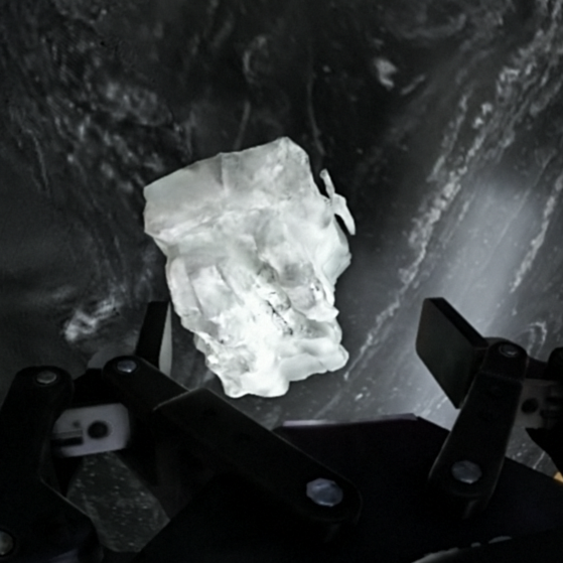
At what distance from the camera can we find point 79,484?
26.1 cm

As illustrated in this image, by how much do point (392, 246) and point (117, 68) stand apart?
0.433 ft

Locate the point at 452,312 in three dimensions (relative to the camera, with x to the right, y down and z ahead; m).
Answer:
(0.055, 0.011, 0.150)

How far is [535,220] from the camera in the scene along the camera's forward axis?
7.63 inches

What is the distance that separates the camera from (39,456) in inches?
3.03

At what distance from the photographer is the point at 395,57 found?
16.7 cm

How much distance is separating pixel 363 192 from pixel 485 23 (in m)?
0.09

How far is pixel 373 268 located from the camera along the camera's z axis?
0.20m

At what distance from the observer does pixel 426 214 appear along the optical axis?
19.3 centimetres

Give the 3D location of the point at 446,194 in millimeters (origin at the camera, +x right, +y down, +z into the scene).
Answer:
(68, -34, 189)

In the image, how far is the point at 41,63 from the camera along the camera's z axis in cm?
16.5

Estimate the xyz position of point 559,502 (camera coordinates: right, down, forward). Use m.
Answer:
(0.053, 0.042, 0.075)

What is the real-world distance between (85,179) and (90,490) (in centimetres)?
19.2

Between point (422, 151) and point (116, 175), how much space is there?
0.12m

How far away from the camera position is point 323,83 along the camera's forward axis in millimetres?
171

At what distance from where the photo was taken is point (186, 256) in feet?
0.47

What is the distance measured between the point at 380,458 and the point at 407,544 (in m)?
0.02

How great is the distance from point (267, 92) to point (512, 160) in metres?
0.10
